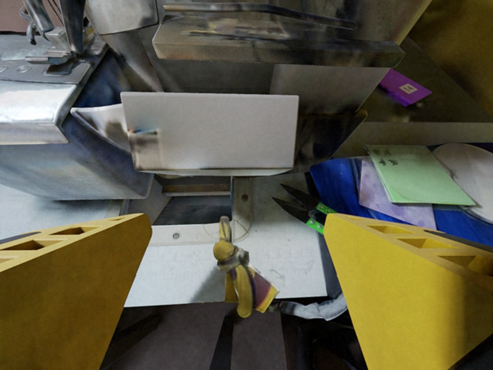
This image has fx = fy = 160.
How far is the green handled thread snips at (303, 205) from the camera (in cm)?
16.0
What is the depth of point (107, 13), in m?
0.079
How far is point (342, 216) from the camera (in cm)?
7.7
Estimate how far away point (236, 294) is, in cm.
12.2
